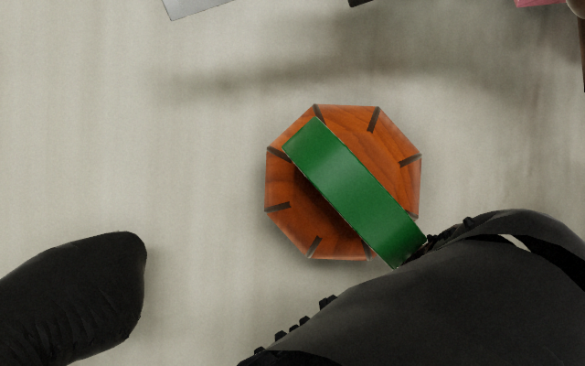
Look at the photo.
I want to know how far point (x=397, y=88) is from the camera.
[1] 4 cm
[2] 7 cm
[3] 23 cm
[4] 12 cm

[4] 12 cm

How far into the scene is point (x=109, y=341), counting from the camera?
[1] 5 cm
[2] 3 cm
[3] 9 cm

[3] 9 cm

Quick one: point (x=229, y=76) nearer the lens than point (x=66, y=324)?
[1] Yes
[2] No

[2] No

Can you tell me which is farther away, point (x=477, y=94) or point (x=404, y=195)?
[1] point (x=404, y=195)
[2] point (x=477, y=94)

[2] point (x=477, y=94)

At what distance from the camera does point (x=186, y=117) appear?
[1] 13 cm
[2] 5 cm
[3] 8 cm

[1] 13 cm

